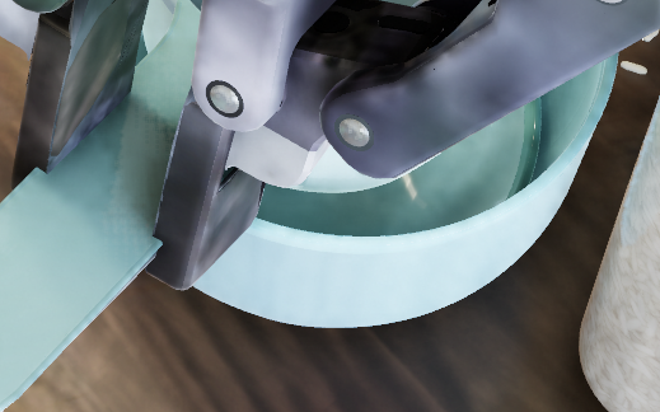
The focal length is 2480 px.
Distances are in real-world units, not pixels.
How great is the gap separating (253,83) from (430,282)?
94 millimetres

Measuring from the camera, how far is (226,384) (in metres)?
0.438

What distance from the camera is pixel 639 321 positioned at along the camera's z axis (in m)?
0.410

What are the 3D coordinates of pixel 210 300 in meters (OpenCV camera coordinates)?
(-0.022, 0.017, 0.447)

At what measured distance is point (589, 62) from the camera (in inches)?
11.42

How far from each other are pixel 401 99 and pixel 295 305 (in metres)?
0.105

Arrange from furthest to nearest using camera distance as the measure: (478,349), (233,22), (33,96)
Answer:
(478,349) > (33,96) > (233,22)

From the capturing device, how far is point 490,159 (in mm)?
450

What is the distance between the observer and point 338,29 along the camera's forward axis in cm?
32.4

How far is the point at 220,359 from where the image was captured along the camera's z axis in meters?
0.441

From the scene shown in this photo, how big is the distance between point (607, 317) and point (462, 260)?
3.2cm

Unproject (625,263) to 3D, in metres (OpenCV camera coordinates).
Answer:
(0.048, 0.009, 0.406)

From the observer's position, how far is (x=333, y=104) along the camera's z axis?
0.315 m

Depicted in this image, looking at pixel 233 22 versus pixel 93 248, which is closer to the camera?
pixel 233 22

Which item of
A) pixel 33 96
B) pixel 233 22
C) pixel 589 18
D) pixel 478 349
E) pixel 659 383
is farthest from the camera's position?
pixel 478 349

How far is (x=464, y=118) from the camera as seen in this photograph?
30.5 cm

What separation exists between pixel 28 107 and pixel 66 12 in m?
0.018

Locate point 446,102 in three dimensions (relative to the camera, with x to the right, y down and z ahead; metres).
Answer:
(0.014, -0.013, 0.305)

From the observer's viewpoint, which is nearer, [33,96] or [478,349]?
[33,96]

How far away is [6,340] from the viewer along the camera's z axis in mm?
335

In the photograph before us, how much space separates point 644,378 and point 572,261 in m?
0.044

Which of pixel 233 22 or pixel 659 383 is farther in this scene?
pixel 659 383
